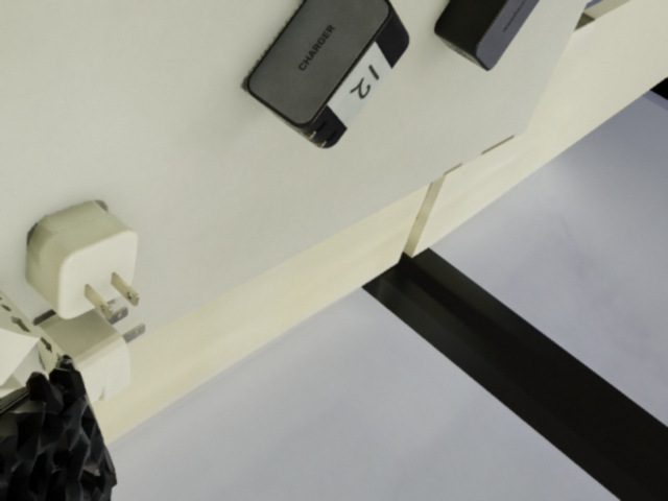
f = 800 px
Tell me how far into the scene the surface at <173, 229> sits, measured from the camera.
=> 14.9in
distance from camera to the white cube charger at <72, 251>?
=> 11.7in
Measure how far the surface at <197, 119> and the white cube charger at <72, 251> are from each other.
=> 3.2in
